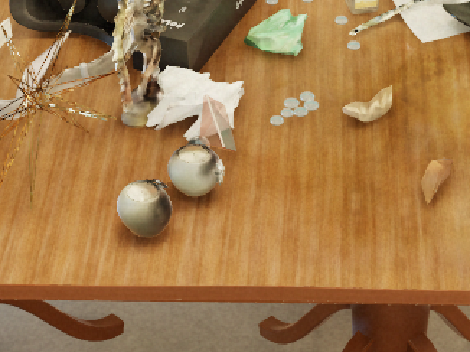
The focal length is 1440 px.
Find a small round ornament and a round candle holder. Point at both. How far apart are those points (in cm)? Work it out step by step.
Small round ornament: at (201, 172), depth ≈ 174.2 cm
Round candle holder: at (150, 217), depth ≈ 168.4 cm
Gap across the image ≈ 7.4 cm
Depth gap = 174.2 − 168.4 = 5.8 cm
Distance = √(gap across the image² + depth gap²) = √(7.4² + 5.8²) = 9.4 cm
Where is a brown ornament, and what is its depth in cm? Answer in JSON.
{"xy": [142, 101], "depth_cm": 187.7}
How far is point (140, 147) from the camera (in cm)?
185.5
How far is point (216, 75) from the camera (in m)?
1.989
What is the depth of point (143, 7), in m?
1.827
